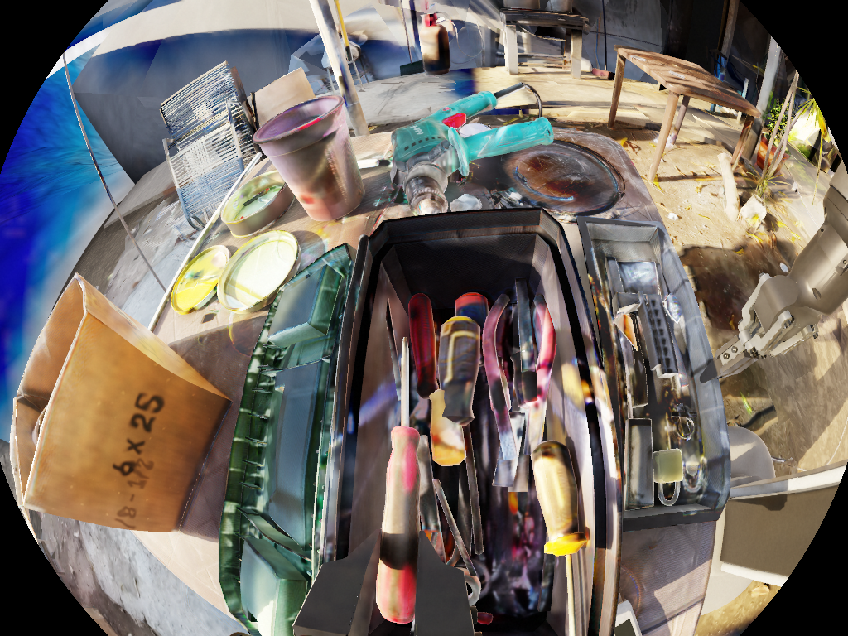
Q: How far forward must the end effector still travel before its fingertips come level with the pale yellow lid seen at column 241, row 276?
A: 26.0 cm
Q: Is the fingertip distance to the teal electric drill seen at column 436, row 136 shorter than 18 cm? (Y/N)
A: N
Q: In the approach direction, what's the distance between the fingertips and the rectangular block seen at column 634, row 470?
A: 8.5 cm
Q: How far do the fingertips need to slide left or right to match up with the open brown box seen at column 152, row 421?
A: Left by 23.0 cm
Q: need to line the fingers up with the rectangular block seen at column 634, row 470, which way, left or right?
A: Right
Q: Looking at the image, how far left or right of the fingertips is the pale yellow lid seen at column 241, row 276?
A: Left by 24.4 cm
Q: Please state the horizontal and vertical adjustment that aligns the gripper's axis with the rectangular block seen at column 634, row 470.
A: Right by 17.1 cm; down by 2.7 cm
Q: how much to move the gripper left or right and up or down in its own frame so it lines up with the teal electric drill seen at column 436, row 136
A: Right by 2.4 cm; up by 34.4 cm
